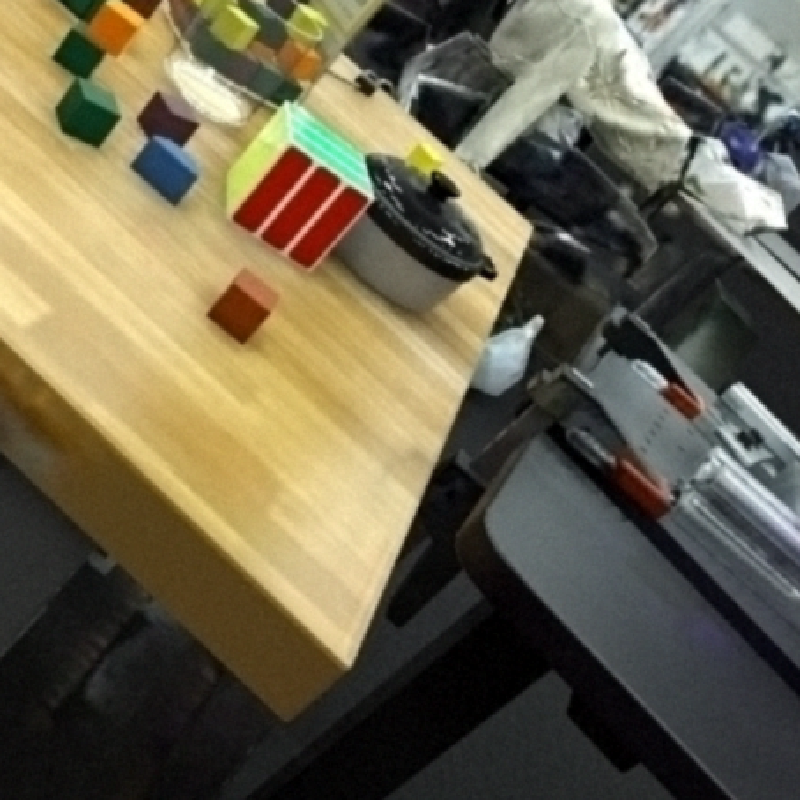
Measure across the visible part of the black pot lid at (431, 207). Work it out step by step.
Physical span ≈ 11.0 cm
Edges: (377, 153), (482, 258)
Span in the image = √((482 − 377)² + (258 − 153)²) = 148 px
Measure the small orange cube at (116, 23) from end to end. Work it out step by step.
Physical span ≈ 3.3 cm
Edges: (100, 45), (129, 7)
Span in the image = √((129 − 100)² + (45 − 7)²) = 48 px
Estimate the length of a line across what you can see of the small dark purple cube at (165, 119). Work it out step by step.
Physical span ≈ 3.5 cm
Edges: (146, 105), (190, 138)
Span in the image = √((190 − 146)² + (138 − 105)²) = 55 px
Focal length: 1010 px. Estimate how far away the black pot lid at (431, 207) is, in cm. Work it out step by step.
Distance = focal length × physical span / span in the image = 1010 × 11.0 / 148 = 75.1 cm
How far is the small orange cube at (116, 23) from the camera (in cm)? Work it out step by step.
Distance = focal length × physical span / span in the image = 1010 × 3.3 / 48 = 69.4 cm
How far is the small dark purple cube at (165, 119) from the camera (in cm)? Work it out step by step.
Distance = focal length × physical span / span in the image = 1010 × 3.5 / 55 = 64.3 cm
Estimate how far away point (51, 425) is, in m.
0.418
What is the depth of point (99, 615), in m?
1.309
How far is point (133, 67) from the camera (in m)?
0.741
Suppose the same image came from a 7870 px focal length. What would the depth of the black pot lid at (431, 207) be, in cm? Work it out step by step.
Distance = focal length × physical span / span in the image = 7870 × 11.0 / 148 = 584.9 cm
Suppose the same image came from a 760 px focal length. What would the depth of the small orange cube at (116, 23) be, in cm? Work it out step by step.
Distance = focal length × physical span / span in the image = 760 × 3.3 / 48 = 52.2 cm
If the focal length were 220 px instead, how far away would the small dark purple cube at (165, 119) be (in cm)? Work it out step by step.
Distance = focal length × physical span / span in the image = 220 × 3.5 / 55 = 14.0 cm
